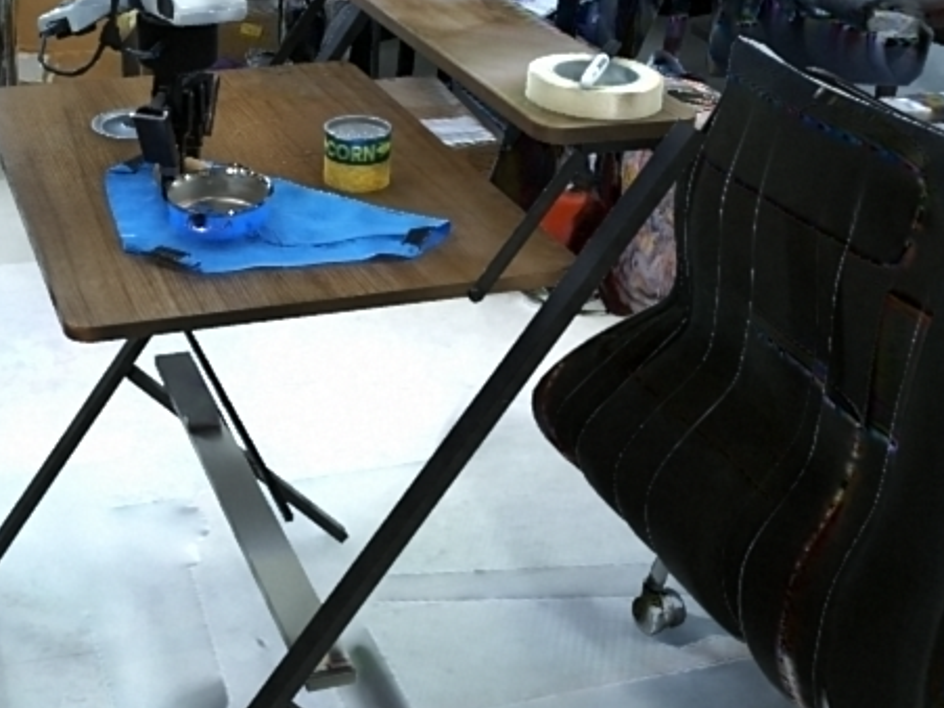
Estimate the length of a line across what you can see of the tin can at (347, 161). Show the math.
Real span ≈ 6.1 cm
Opposite edges: (324, 160), (388, 164)
Span in the image = √((388 - 324)² + (164 - 160)²) = 64 px
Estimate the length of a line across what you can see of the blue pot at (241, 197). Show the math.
Real span ≈ 9.7 cm
Opposite edges: (169, 216), (274, 186)
Span in the image = √((274 - 169)² + (216 - 186)²) = 109 px
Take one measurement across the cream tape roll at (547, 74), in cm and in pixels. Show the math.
Real span ≈ 11.1 cm
Opposite edges: (527, 80), (661, 93)
Span in the image = √((661 - 527)² + (93 - 80)²) = 135 px
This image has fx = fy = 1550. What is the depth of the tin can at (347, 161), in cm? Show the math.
Depth = focal length · real span / span in the image = 1550 · 6.1 / 64 = 147.7 cm
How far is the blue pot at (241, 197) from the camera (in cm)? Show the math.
Depth = focal length · real span / span in the image = 1550 · 9.7 / 109 = 137.9 cm
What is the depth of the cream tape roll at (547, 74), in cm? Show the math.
Depth = focal length · real span / span in the image = 1550 · 11.1 / 135 = 127.4 cm
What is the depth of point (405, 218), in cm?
139.5
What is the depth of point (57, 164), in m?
1.540
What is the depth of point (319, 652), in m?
1.351
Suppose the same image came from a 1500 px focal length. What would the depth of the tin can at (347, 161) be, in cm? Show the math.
Depth = focal length · real span / span in the image = 1500 · 6.1 / 64 = 143.0 cm
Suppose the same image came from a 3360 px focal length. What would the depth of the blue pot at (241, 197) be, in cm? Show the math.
Depth = focal length · real span / span in the image = 3360 · 9.7 / 109 = 299.0 cm
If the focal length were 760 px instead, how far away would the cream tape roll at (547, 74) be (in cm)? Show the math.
Depth = focal length · real span / span in the image = 760 · 11.1 / 135 = 62.5 cm
